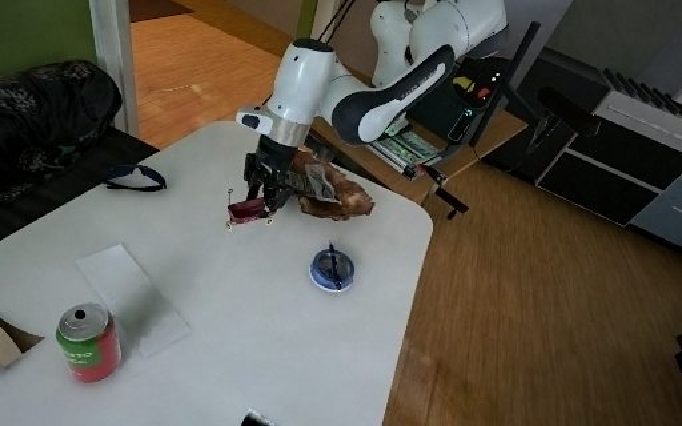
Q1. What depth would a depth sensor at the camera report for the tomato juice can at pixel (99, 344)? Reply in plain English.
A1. Looking through the camera, the tomato juice can at pixel (99, 344) is about 486 millimeters away.

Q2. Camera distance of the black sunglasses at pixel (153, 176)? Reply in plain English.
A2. Along the camera's viewing axis, the black sunglasses at pixel (153, 176) are 879 millimeters out.

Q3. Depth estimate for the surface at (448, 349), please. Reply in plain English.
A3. From the viewpoint of this photo, the surface at (448, 349) is 1669 millimeters away.

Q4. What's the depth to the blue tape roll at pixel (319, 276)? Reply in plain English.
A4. The blue tape roll at pixel (319, 276) sits 776 millimeters from the camera.

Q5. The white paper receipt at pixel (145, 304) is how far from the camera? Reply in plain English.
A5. Measured from the camera, the white paper receipt at pixel (145, 304) is 653 millimeters away.

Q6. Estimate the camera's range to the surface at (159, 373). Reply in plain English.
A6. The camera's distance to the surface at (159, 373) comes out to 578 millimeters.

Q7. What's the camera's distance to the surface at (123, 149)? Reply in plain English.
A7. The picture puts the surface at (123, 149) at a depth of 1258 millimeters.

